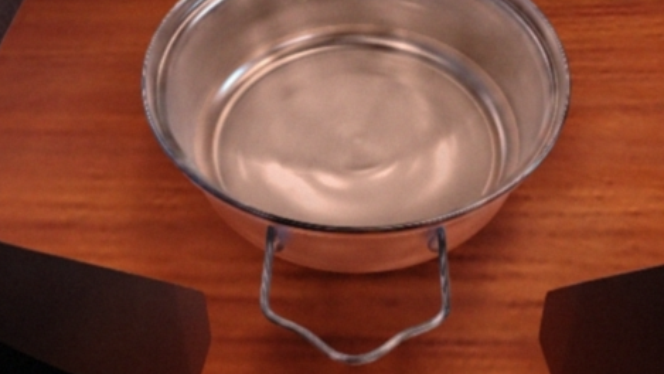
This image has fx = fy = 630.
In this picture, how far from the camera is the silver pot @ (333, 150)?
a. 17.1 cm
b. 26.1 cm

a

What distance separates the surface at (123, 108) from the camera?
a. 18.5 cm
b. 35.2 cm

a

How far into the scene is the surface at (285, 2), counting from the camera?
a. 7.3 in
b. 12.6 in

a

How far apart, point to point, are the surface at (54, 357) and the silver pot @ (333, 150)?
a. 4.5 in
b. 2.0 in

a

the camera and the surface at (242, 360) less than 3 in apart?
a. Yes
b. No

b

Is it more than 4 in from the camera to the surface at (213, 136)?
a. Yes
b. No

a

